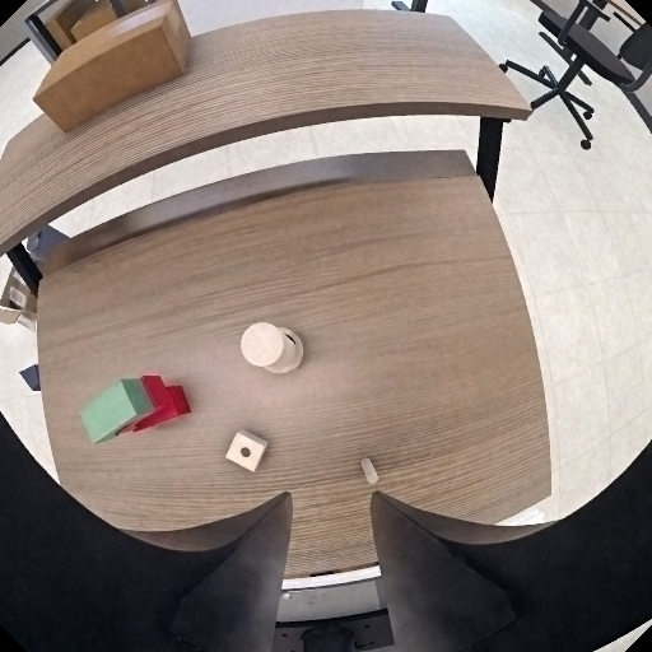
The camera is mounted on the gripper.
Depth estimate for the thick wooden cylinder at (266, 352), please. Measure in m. Depth: 0.196 m.
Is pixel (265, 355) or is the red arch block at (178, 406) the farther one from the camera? The red arch block at (178, 406) is further away.
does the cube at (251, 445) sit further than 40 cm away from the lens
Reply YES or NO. NO.
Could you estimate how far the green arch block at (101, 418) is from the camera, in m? The green arch block at (101, 418) sits about 0.192 m away.
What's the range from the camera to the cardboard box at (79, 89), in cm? It's 15.3 cm away.
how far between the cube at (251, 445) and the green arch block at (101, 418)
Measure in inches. Close to 5.4 in.
